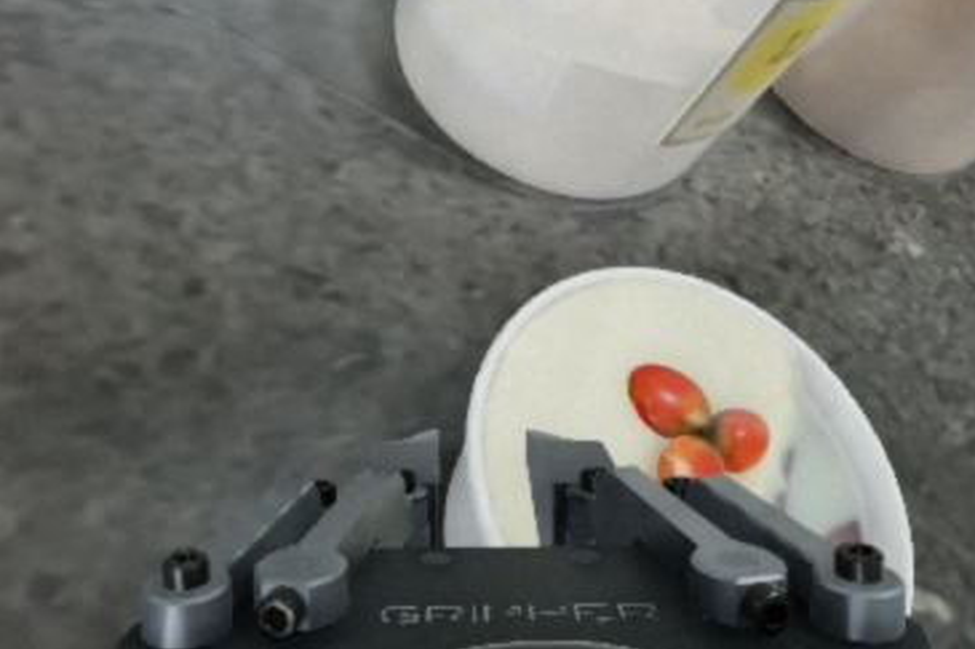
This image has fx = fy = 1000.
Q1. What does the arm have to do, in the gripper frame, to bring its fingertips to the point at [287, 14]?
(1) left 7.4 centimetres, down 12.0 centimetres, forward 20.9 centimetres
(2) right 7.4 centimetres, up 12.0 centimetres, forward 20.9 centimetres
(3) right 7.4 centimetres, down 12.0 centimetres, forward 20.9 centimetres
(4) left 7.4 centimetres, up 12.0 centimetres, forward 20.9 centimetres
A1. 4

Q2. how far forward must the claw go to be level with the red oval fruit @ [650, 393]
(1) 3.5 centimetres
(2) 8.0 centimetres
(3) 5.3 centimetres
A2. 3

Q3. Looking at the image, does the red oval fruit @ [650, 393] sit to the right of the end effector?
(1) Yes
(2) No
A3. 1

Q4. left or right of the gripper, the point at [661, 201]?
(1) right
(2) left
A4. 1

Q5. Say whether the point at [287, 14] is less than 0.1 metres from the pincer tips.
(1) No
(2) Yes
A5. 1

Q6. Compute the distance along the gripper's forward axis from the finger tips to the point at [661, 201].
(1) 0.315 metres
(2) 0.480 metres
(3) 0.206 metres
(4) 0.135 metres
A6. 3

